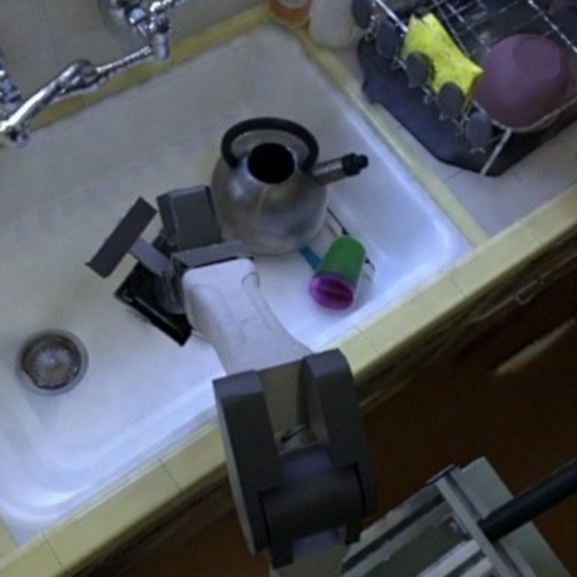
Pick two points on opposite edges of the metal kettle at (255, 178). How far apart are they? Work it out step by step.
Real span ~ 18.6 cm
Opposite edges: (217, 159), (325, 215)
Span in the image = sqrt((325 - 217)**2 + (215 - 159)**2) = 122 px
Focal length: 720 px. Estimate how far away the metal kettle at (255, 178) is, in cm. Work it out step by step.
Depth = focal length * real span / span in the image = 720 * 18.6 / 122 = 109.8 cm
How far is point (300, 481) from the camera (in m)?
0.47
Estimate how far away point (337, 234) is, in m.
1.18
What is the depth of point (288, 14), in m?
1.08
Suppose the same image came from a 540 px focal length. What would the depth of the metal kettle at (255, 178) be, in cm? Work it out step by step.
Depth = focal length * real span / span in the image = 540 * 18.6 / 122 = 82.3 cm
